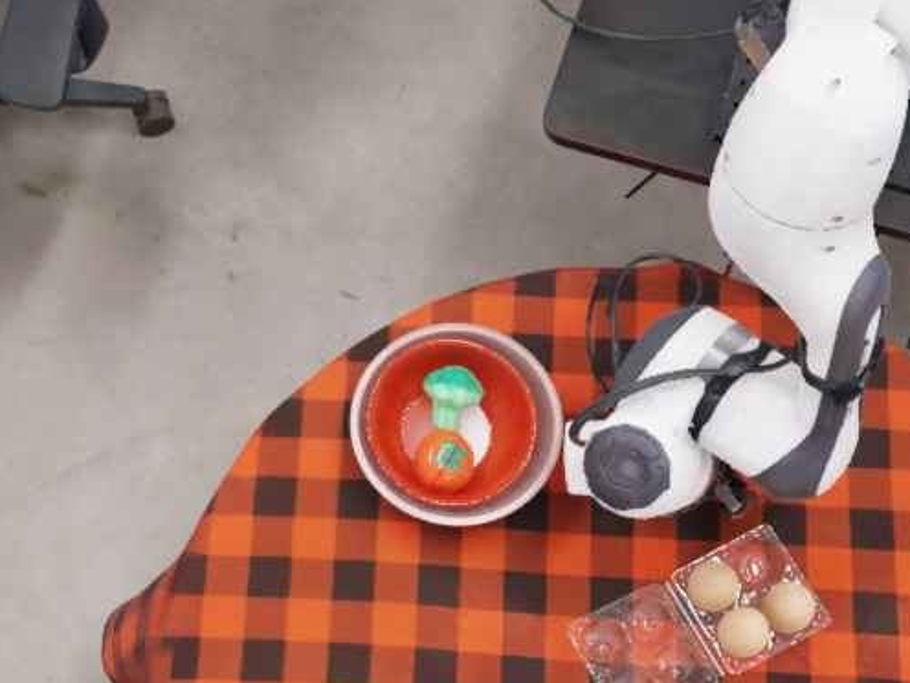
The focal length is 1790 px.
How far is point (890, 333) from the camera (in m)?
2.541
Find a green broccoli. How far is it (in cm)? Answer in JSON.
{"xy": [454, 386], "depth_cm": 172.4}
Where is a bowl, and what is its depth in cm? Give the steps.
Pixel: (406, 503)
Edge pixels: (350, 424), (562, 424)
Size in the image = 562 − 350 = 212 px
Physical size ≈ 20.0 cm
Depth = focal length × physical size / size in the image = 1790 × 20.0 / 212 = 168.9 cm
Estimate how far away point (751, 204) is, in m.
1.220
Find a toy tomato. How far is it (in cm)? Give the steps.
Pixel: (428, 461)
Edge pixels: (418, 478), (446, 429)
Size in the image = √((446 − 418)² + (478 − 429)²) = 56 px
Physical size ≈ 5.4 cm
Depth = focal length × physical size / size in the image = 1790 × 5.4 / 56 = 172.6 cm
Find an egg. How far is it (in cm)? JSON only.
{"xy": [786, 597], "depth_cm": 162.2}
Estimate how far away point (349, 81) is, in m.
2.763
